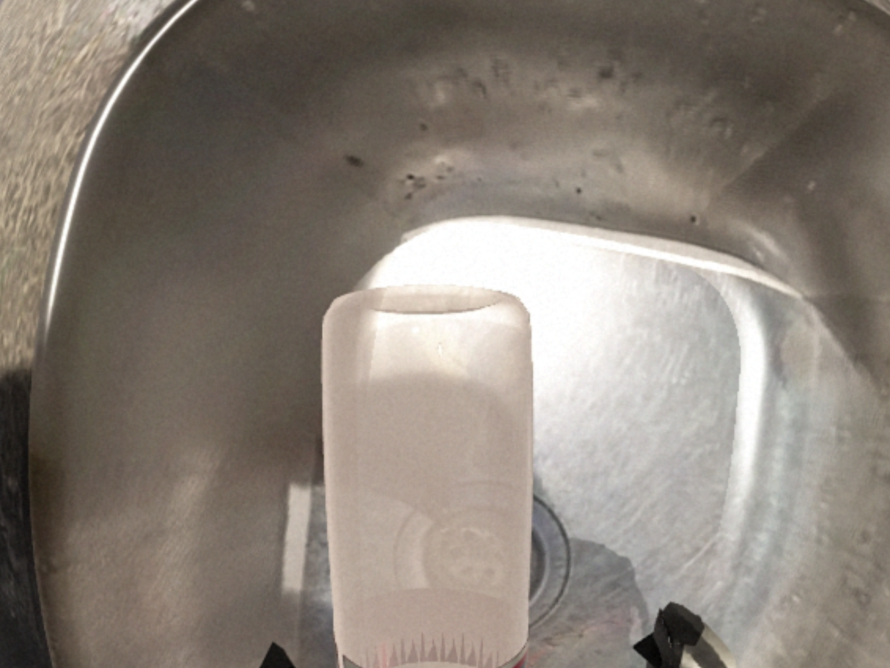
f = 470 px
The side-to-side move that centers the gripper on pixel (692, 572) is 122mm right.
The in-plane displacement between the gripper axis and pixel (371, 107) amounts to 34mm left and 193mm up.
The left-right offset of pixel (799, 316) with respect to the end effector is 166mm right.
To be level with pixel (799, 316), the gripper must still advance 42mm.
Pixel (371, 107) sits 151mm from the camera.
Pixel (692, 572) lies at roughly 202mm from the camera.
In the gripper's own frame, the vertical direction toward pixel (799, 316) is up.
